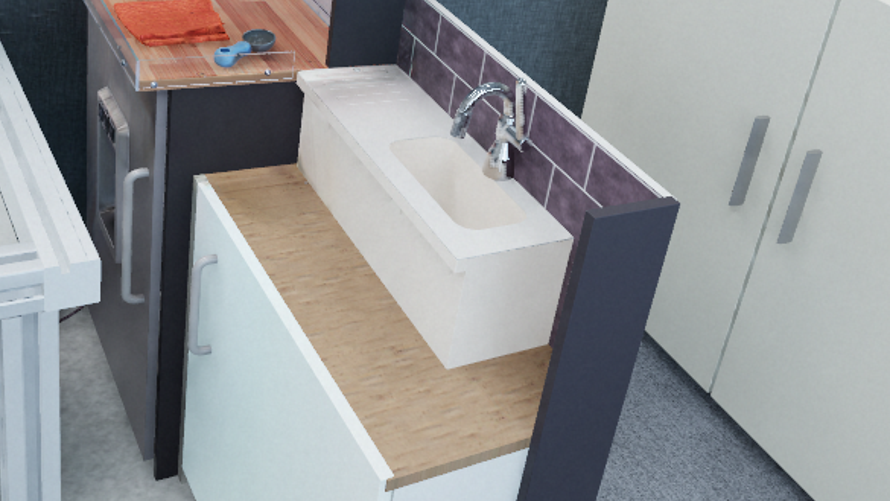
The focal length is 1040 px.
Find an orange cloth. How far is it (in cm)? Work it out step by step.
Position in the image: (204, 25)
Edge pixels: (124, 25), (220, 17)
Size in the image = sqrt((220 - 124)^2 + (25 - 17)^2) = 96 px
Physical size: about 10.7 cm
Distance from the camera = focal length * physical size / size in the image = 1040 * 10.7 / 96 = 115.9 cm
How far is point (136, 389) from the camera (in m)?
1.300
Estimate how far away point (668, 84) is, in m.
1.615
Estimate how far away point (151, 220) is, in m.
1.151
